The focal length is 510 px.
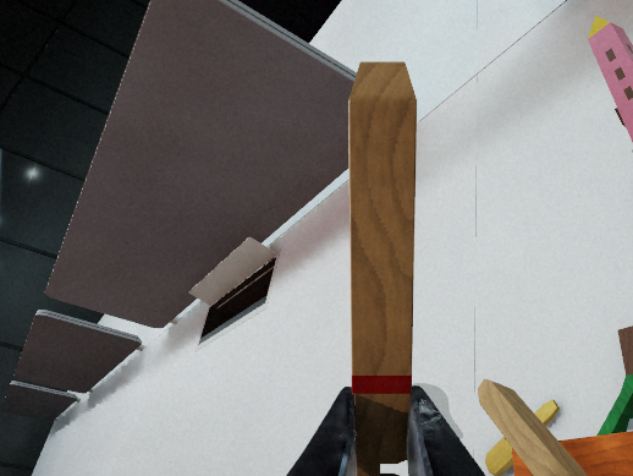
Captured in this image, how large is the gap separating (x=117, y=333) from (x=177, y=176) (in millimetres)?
1046

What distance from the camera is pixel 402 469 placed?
0.444 meters

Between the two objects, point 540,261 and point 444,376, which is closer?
point 540,261

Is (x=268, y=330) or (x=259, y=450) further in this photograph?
(x=268, y=330)

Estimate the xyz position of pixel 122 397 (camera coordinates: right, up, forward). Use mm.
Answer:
(-641, -530, 1830)

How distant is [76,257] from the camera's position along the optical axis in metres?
1.224

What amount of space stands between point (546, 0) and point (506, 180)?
21.1 cm

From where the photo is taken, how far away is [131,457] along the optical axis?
1367mm

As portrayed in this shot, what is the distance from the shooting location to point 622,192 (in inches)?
13.42

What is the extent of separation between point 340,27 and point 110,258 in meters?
0.750

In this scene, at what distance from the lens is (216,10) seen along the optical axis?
1.848 ft

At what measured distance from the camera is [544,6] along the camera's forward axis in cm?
50.6

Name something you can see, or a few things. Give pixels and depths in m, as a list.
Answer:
- cable hatch lid (241, 266): 1.053 m
- bar (372, 301): 0.098 m

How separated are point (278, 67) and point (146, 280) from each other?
81.1cm

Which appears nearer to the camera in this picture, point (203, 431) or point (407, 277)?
point (407, 277)

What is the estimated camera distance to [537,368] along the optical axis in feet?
1.163

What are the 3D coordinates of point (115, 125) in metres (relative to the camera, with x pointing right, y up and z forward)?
(-0.288, 0.164, 0.774)

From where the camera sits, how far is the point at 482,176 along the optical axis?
495 millimetres
